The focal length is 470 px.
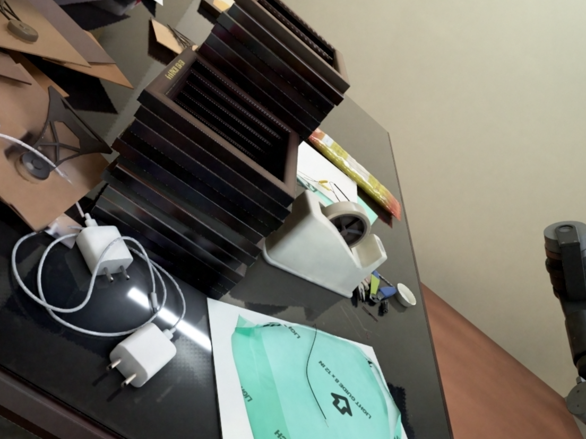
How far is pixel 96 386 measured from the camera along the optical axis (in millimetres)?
400

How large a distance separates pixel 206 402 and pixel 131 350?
0.331 feet

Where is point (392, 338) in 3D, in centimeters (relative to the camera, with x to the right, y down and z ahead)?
(17.3, 20.7, 81.1)

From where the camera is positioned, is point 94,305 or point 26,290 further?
point 94,305

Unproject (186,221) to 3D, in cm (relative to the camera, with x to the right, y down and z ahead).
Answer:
(-11.6, 0.2, 50.6)

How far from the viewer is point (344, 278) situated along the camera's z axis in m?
0.773

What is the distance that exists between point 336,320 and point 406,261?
0.440 m

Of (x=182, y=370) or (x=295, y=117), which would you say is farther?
(x=295, y=117)

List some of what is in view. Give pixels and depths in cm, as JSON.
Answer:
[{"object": "white charger", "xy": [144, 343], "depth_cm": 42.8}, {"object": "white charging cable", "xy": [157, 312], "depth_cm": 49.1}]

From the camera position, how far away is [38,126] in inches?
19.62

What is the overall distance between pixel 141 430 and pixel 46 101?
370 millimetres

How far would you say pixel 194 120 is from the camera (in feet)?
1.482

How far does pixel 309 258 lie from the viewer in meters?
0.728

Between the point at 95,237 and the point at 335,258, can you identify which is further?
the point at 335,258

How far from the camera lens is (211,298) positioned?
57.2cm

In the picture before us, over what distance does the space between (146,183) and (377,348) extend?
463 mm

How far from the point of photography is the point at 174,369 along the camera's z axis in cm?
46.6

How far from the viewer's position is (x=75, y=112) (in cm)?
55.5
